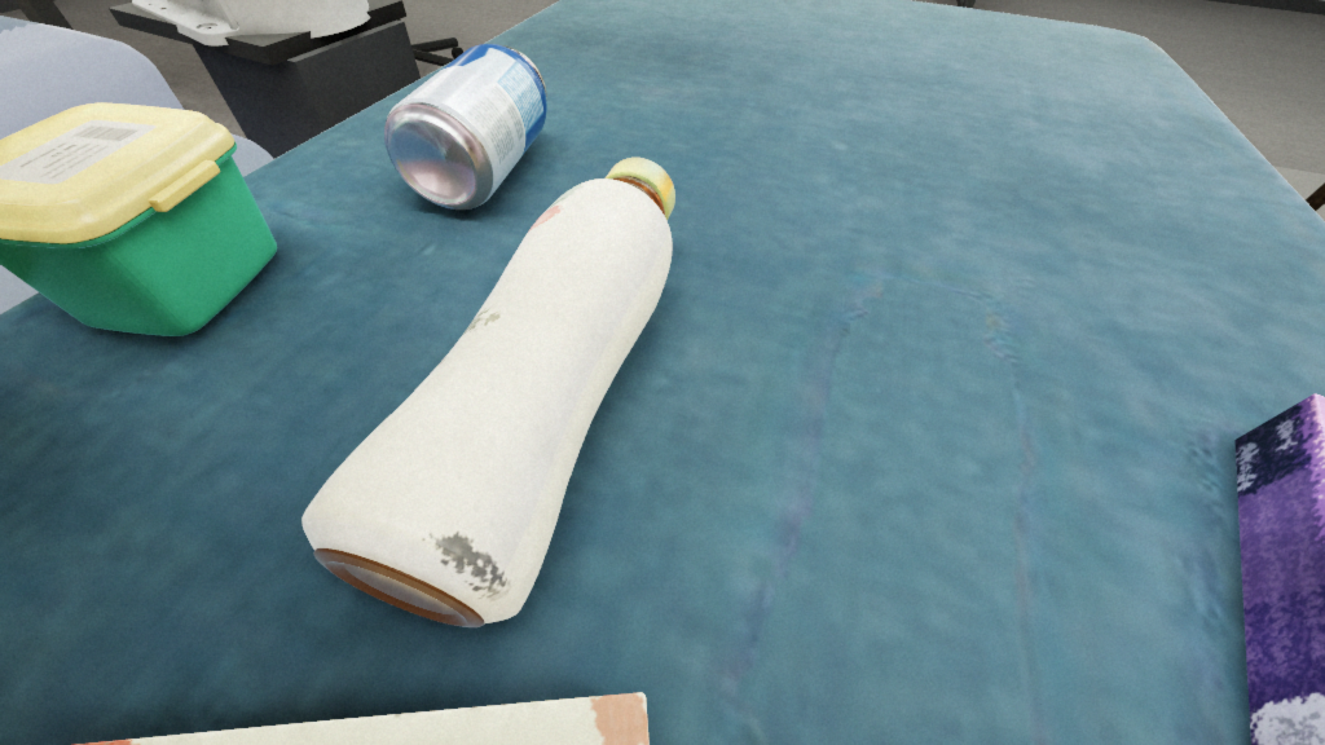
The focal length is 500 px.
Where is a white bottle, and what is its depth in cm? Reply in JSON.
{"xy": [444, 498], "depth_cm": 12.3}
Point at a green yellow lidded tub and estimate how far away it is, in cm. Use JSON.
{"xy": [158, 180], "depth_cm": 20.2}
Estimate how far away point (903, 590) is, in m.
0.176
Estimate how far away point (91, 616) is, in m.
0.159
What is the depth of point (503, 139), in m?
0.292
